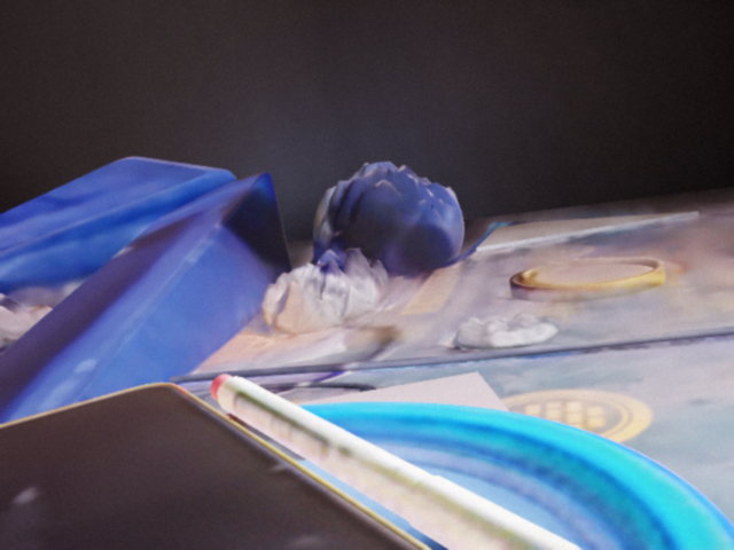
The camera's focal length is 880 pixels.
less depth (the off-white pen at pixel (470, 518) vs pixel (635, 370)): off-white pen at pixel (470, 518)
camera depth of pixel (120, 398) (centimeters): 25.0
pixel (408, 415) distance from lens (centimeters): 22.7
pixel (678, 429) distance from lens (centimeters): 73.0
how much farther pixel (640, 250) is than pixel (602, 472) (centimeters): 143.9
Distance (pixel (408, 415), the off-white pen at pixel (470, 518)) (centimeters): 7.1
